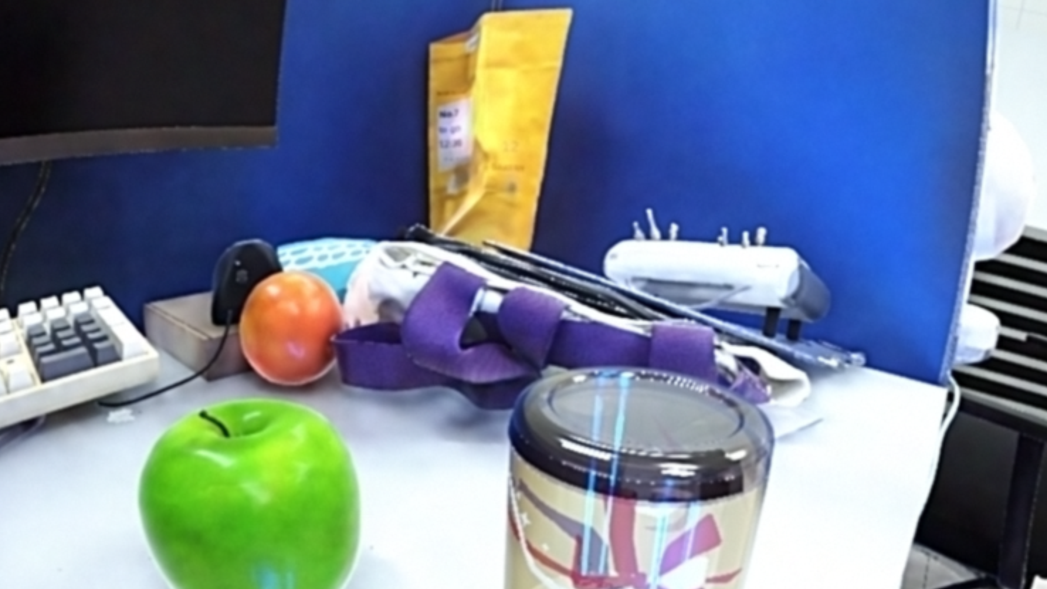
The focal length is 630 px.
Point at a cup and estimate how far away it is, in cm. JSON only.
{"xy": [680, 459], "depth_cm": 14.5}
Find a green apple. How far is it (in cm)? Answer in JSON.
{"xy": [230, 523], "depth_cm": 15.5}
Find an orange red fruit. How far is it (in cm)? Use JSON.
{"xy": [304, 310], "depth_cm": 37.2}
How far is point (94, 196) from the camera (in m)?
0.398
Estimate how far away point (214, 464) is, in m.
0.159
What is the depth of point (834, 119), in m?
0.533
